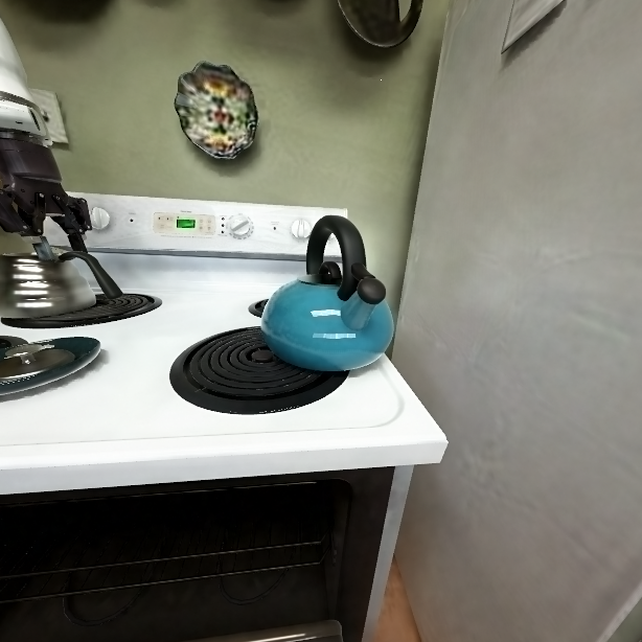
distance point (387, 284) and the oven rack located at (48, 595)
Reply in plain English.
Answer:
Just about 1014 mm.
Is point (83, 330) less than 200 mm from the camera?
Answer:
no
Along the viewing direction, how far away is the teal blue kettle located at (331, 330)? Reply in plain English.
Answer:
280 mm or so.
